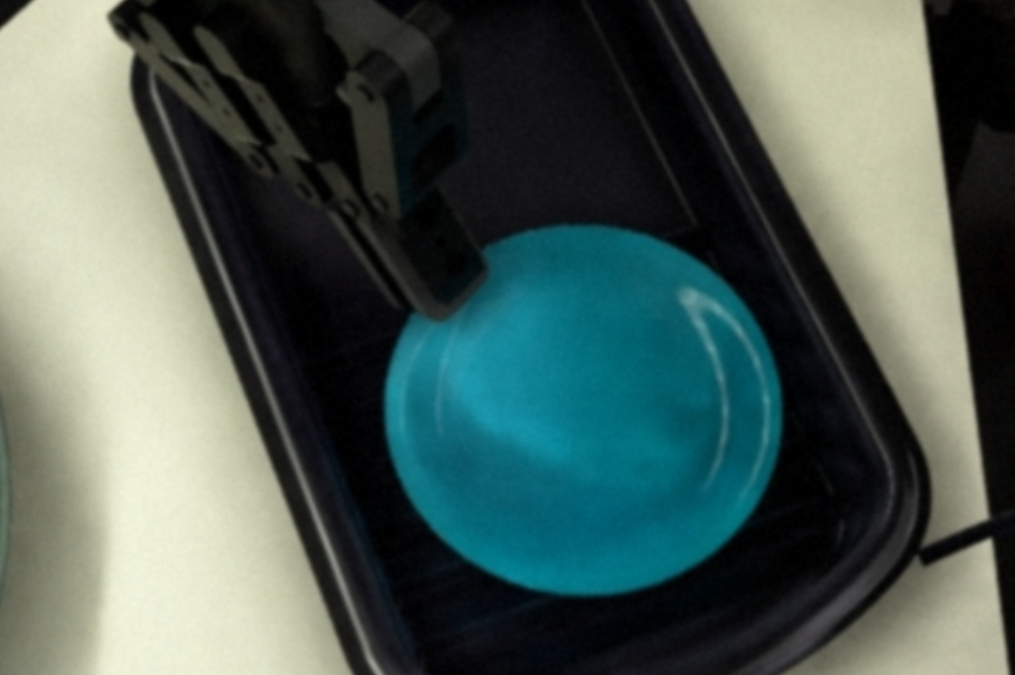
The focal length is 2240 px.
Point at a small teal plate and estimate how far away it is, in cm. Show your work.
Pixel: (623, 355)
Endpoints: (446, 543), (724, 283)
Apparent size = √((724 − 446)² + (543 − 283)²) = 381 px
Real size ≈ 10.1 cm
Depth = focal length × real size / apparent size = 2240 × 10.1 / 381 = 59.4 cm
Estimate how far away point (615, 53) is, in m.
0.650
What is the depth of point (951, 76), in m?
0.710
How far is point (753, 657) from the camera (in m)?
0.542
